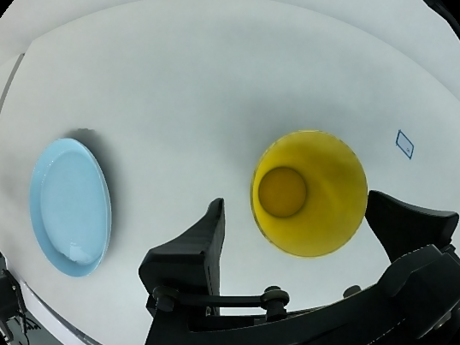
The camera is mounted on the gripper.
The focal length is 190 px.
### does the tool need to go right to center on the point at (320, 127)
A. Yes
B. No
A. Yes

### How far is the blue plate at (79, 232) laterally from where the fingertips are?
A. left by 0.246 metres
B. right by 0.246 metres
A. left by 0.246 metres

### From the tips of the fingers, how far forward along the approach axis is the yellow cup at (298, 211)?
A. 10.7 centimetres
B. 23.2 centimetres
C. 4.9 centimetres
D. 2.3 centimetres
C. 4.9 centimetres

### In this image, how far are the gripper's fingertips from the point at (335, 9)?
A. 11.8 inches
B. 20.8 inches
A. 11.8 inches

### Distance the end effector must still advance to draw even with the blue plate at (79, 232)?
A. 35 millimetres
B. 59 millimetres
A. 35 millimetres

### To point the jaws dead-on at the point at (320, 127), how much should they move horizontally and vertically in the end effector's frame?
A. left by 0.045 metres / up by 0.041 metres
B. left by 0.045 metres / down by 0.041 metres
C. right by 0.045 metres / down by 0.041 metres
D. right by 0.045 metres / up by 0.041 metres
D. right by 0.045 metres / up by 0.041 metres

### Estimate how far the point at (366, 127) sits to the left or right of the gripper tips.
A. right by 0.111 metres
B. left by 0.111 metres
A. right by 0.111 metres

